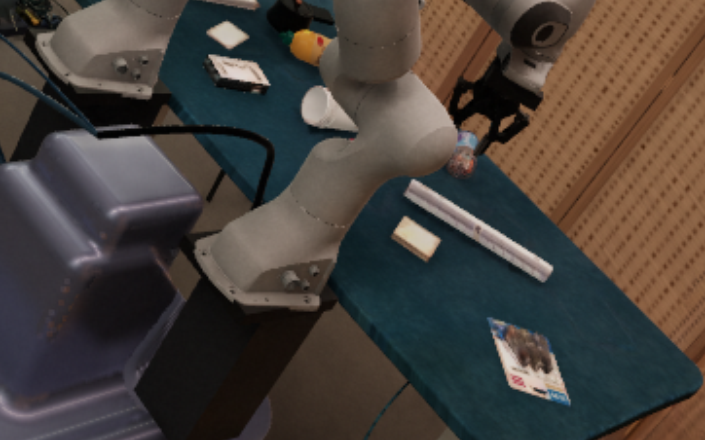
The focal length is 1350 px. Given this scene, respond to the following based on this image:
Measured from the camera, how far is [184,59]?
2.492 meters

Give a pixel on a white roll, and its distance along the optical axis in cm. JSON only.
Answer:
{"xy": [507, 250], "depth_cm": 250.6}

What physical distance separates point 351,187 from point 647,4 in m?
1.527

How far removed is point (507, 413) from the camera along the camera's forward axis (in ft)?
7.031

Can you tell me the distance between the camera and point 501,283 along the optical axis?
2.452m

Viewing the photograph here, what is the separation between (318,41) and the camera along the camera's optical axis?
8.878 ft

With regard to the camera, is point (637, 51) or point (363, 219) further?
point (637, 51)

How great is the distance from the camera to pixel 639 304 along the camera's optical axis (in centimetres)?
317.1

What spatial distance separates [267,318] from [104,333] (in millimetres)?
309

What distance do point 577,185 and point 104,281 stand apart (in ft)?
5.424

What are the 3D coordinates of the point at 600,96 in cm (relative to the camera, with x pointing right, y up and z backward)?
(60.3, 30.0, -333.1)

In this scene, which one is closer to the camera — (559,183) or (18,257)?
(18,257)

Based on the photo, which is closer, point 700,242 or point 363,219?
point 363,219

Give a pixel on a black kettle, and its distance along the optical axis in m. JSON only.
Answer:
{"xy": [293, 22], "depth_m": 2.740}

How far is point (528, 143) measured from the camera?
3478 millimetres

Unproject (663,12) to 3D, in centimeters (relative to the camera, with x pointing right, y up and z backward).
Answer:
(72.3, 48.3, -320.9)

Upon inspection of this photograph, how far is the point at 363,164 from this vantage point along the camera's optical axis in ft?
6.285

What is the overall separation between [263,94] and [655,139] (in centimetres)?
111.8

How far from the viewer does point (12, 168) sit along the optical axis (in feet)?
6.751

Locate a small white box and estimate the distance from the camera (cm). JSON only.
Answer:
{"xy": [230, 71], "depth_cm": 249.3}
